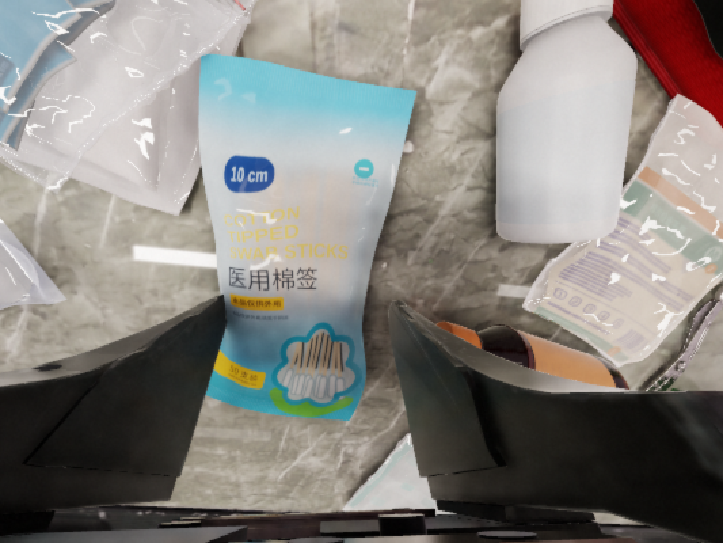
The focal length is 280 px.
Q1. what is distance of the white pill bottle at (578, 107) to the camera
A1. 10.7 cm

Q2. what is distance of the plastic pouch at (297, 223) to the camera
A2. 12.3 cm

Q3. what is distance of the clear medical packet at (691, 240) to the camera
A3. 16.0 cm

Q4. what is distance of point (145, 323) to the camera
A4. 14.8 cm

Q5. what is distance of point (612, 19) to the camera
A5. 14.0 cm

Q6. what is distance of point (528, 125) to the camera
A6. 11.6 cm

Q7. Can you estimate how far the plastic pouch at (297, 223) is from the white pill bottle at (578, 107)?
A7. 11.3 cm

